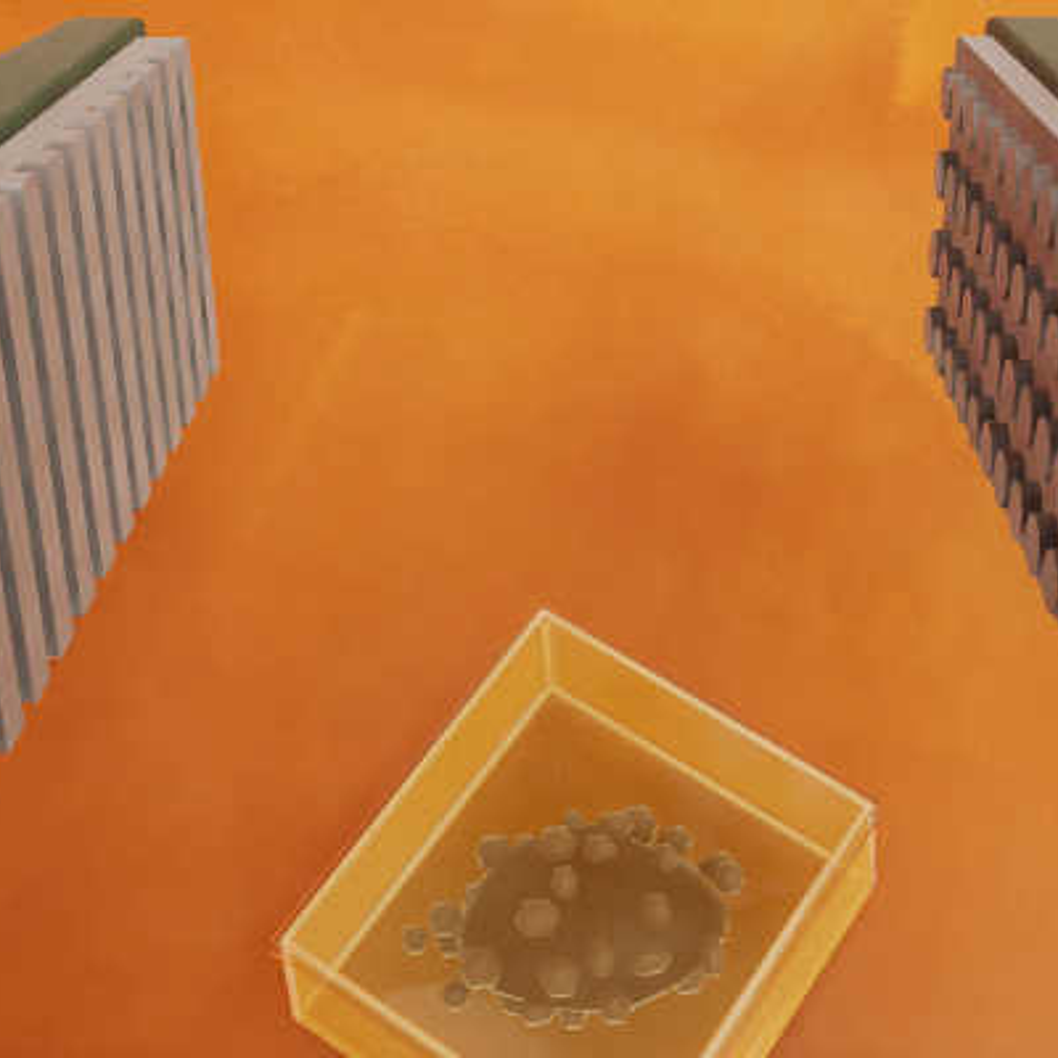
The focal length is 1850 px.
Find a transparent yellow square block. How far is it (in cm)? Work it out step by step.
Position in the image: (691, 905)
Endpoints: (391, 788), (781, 1034)
Apparent span = √((781 − 391)² + (1034 − 788)²) = 461 px
Actual span ≈ 3.1 cm
Distance from the camera = focal length × actual span / apparent span = 1850 × 3.1 / 461 = 12.4 cm
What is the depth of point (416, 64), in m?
0.178
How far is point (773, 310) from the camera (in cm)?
16.2
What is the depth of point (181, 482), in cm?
15.4
